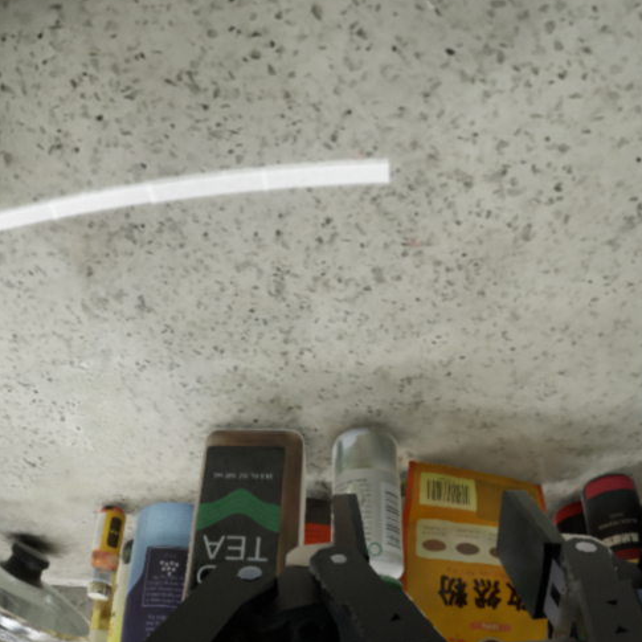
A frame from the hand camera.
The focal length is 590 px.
Estimate, in the real 3D scene, the distance from point (229, 343) to point (485, 522). Roughly is fine. 0.20 meters.
Looking at this photo, is point (485, 522) or point (618, 253) farther from where the picture was taken? Point (485, 522).
depth from camera for point (499, 596)
Roughly is fine. 0.32 meters.
What's the distance from my viewpoint to point (491, 372)? Roughly is fine. 0.30 meters.
